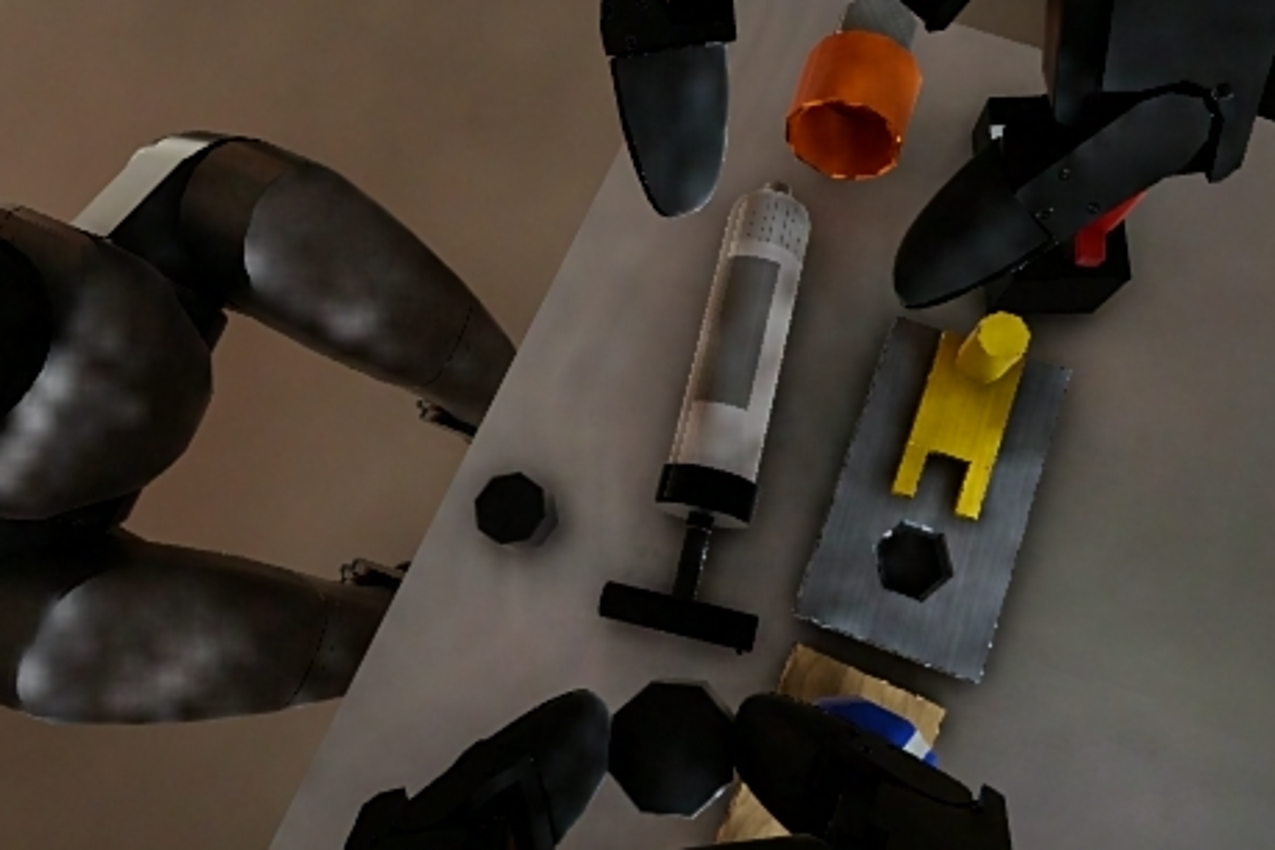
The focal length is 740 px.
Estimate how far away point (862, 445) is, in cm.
28.9
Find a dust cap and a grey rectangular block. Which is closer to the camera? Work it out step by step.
Dust cap: pixel (676, 734), depth ≈ 16.4 cm
Grey rectangular block: pixel (912, 481), depth ≈ 27.8 cm
Depths: 16.4 < 27.8
Answer: dust cap
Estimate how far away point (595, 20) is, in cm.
125.1
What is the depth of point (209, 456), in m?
1.124
